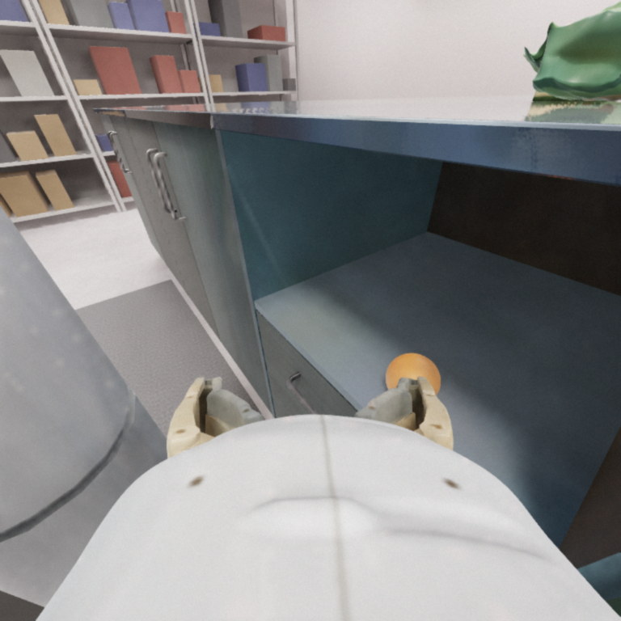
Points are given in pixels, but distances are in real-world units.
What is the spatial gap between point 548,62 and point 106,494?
0.51 meters

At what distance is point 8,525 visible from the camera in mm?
182

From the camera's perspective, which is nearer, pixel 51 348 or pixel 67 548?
pixel 51 348

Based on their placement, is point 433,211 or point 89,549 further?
point 433,211

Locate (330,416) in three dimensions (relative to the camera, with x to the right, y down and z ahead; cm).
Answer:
(0.5, 2.8, 7.2)

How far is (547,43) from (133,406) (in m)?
0.49

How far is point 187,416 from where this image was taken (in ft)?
0.35

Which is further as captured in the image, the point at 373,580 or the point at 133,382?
the point at 133,382

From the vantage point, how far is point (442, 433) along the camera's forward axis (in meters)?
0.09

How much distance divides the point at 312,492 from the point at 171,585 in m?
0.02

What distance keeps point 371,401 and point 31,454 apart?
0.22m

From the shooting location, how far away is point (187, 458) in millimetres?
55

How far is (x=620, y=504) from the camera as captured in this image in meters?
0.21

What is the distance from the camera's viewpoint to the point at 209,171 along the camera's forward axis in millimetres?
494

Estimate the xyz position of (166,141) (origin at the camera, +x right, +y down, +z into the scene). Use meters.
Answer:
(-0.331, -0.389, 0.640)

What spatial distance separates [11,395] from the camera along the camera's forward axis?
0.527 ft

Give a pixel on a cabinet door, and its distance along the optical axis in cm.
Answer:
(217,260), 68.6 cm

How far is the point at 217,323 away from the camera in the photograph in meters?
1.01
